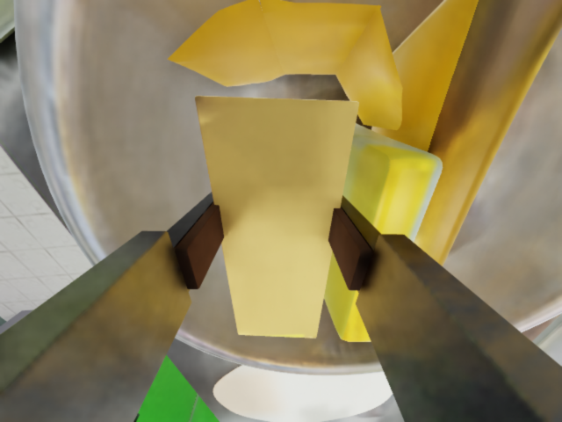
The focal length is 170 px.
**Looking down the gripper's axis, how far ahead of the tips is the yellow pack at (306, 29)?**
0.7 centimetres or so.

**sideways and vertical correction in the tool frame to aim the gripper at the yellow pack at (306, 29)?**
The in-plane displacement from the gripper axis to the yellow pack at (306, 29) amounts to 1.1 centimetres to the right and 6.6 centimetres up.

